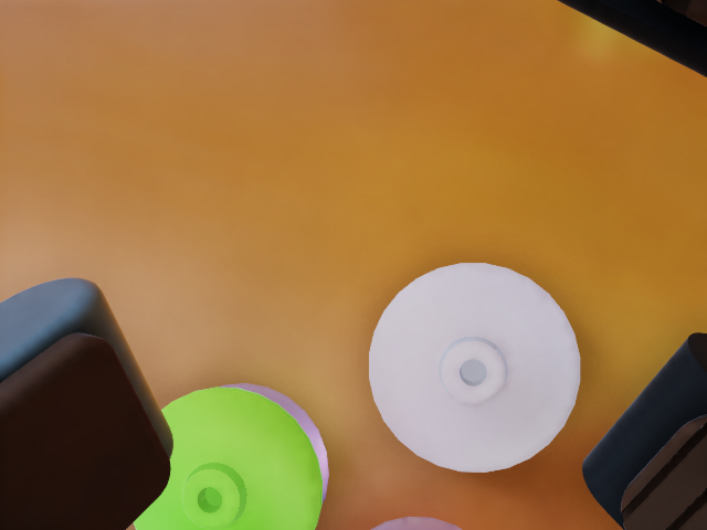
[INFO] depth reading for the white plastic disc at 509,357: 91 mm.
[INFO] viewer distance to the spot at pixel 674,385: 80 mm.
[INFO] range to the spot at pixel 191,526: 96 mm.
